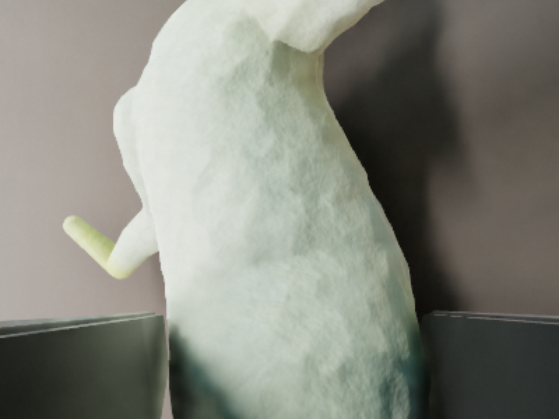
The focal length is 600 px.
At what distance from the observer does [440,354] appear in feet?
0.281

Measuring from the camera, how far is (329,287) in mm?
82

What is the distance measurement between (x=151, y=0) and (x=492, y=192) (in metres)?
0.105

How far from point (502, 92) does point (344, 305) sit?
0.150 ft

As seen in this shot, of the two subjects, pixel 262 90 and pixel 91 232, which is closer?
pixel 262 90

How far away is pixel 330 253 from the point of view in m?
0.084

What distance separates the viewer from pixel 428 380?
0.087 metres

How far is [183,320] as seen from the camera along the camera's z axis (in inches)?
3.43

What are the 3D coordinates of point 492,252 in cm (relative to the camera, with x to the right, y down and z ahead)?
(3.5, 0.7, 10.1)

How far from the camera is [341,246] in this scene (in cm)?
8.6

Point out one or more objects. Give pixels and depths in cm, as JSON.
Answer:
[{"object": "cream white animal toy", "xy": [295, 320], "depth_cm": 7.8}]

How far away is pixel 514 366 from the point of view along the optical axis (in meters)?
0.064

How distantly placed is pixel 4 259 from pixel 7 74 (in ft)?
0.231

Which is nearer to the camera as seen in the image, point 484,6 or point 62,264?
point 484,6

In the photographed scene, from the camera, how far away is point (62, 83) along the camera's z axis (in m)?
0.193

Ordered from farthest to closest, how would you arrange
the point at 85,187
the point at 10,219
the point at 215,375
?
the point at 10,219 > the point at 85,187 > the point at 215,375

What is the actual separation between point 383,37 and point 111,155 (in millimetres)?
95

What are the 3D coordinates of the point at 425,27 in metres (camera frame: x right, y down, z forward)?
(0.026, -0.032, 0.107)
